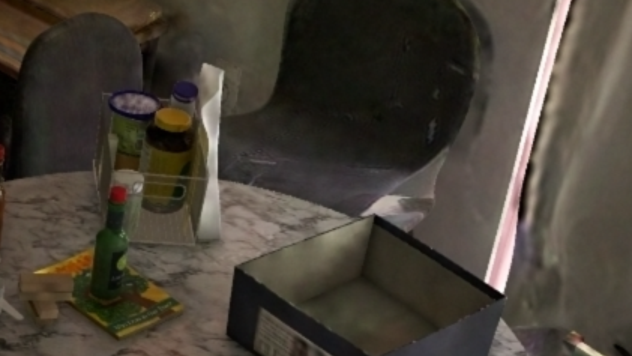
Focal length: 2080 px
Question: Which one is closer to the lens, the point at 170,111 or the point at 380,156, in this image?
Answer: The point at 170,111 is in front.

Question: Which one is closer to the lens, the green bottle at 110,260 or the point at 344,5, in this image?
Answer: The green bottle at 110,260 is in front.

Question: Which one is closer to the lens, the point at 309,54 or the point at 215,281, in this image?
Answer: The point at 215,281 is in front.

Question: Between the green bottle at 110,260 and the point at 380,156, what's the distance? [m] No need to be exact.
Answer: 1.3 m or so.

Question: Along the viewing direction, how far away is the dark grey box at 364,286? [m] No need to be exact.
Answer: About 3.2 m from the camera.

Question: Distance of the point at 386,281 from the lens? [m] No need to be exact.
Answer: Looks like 3.2 m.

